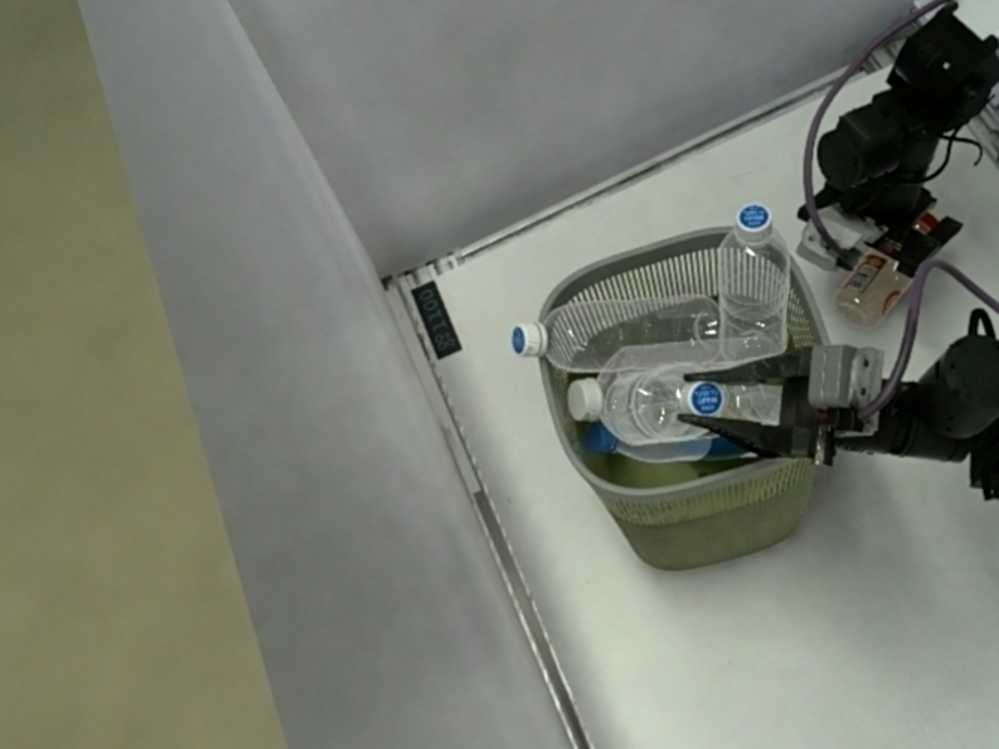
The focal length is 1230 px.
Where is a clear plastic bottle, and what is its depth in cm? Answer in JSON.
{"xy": [636, 401], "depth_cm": 104.5}
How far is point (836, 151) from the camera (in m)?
1.147
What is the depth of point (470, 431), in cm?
147.1
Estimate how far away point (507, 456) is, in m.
1.447
